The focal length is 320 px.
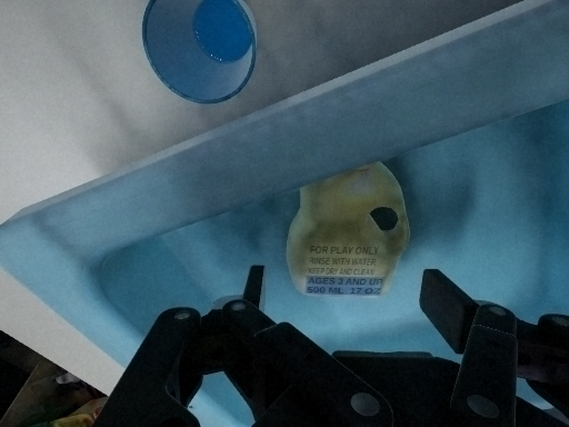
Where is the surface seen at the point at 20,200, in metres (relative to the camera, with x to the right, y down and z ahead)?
(-0.183, -0.009, 0.222)

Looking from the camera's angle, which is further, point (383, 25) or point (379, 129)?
point (383, 25)

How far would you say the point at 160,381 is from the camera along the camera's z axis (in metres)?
0.08

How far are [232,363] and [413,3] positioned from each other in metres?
0.17

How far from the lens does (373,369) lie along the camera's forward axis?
8.7cm

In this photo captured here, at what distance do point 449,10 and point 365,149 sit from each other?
0.12m

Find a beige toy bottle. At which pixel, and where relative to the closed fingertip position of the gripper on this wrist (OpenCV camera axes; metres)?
(342, 234), offset (-0.001, -0.023, -0.016)

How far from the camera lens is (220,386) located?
0.625 feet

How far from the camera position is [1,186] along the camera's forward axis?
21.6cm

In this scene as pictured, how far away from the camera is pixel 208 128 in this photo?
7.44 inches

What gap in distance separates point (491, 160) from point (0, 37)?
0.25m

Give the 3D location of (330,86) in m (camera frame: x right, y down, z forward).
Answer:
(0.012, -0.034, 0.086)

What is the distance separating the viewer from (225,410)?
18.8 cm

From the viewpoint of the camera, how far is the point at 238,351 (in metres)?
0.11

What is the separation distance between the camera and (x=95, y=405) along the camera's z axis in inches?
44.28

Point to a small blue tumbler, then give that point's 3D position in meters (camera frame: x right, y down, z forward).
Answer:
(177, 40), at (-0.047, -0.075, 0.139)

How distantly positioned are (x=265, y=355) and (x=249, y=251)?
107mm

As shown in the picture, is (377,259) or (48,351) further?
(48,351)

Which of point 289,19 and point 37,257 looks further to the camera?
point 289,19
